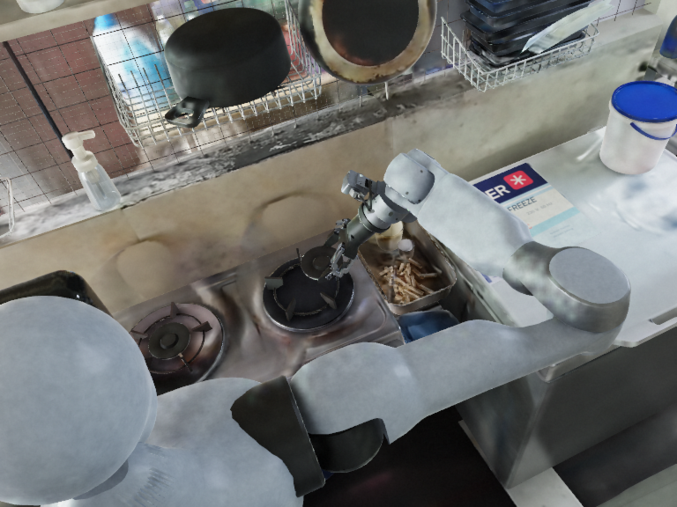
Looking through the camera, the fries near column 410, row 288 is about one hundred twenty-six centimetres away.
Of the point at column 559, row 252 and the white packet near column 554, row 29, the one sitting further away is the white packet near column 554, row 29.
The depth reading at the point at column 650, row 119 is one hundred twenty centimetres.
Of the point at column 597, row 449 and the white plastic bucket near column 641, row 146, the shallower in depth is the white plastic bucket near column 641, row 146.
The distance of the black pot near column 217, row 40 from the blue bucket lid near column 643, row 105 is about ninety-nine centimetres.
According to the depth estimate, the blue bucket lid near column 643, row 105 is one hundred twenty-four centimetres from the camera.
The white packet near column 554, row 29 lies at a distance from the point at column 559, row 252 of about sixty-seven centimetres.
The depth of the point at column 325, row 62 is ninety-two centimetres.
